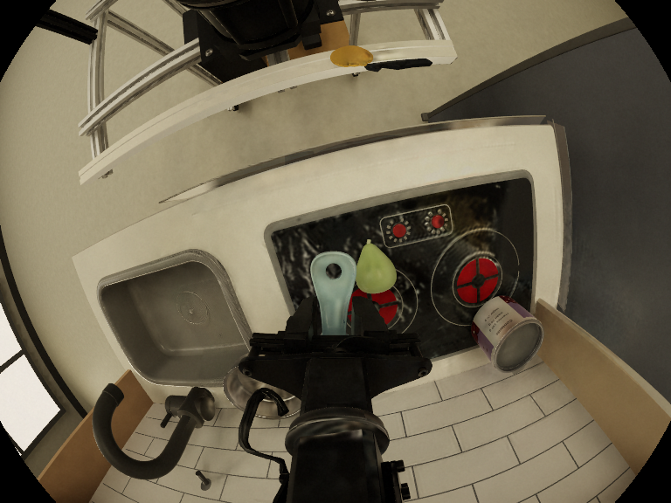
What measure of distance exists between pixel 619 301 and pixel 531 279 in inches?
9.24

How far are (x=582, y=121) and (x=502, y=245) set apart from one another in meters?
0.29

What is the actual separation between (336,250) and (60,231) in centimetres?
184.1

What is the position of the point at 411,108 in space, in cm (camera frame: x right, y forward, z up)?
(26.7, 79.3, 50.4)

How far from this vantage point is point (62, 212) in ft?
2.98

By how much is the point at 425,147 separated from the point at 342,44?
2.421 ft

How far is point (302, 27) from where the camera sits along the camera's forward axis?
0.15 metres

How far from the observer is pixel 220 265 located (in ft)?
0.79

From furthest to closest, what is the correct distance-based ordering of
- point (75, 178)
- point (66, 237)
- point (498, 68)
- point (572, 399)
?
point (66, 237)
point (75, 178)
point (498, 68)
point (572, 399)

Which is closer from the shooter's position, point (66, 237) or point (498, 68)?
point (498, 68)

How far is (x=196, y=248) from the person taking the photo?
0.779ft

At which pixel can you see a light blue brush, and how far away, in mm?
[333, 313], 179 mm

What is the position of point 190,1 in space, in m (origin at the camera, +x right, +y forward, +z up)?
(-0.083, 0.081, 0.144)

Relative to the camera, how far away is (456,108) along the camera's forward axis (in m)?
0.59

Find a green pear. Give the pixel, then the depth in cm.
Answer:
[381, 278], 20.0 cm

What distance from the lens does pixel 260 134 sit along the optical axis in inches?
32.63

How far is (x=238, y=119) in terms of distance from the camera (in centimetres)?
81.2

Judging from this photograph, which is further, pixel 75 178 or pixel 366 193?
pixel 75 178

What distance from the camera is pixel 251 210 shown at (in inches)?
8.91
